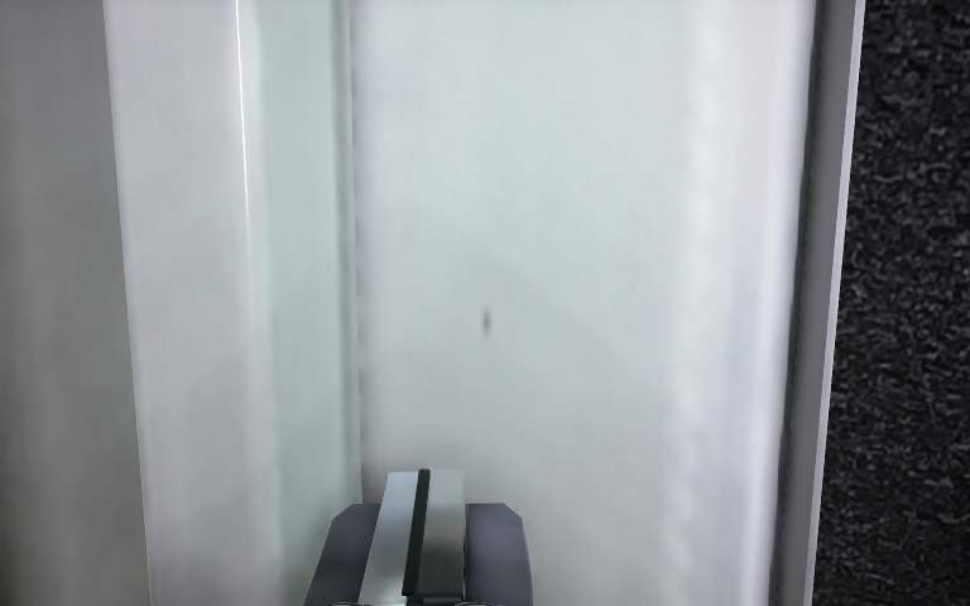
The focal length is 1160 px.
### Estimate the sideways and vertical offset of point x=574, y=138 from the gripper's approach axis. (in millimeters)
Right 20 mm, up 50 mm.

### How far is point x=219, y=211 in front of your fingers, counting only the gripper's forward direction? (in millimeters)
15 mm.

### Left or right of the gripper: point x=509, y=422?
Right.

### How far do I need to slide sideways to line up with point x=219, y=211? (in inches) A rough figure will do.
Left 1 in.

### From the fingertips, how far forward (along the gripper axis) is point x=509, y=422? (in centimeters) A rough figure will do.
3 cm.

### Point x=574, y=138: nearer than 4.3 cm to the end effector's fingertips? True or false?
False.

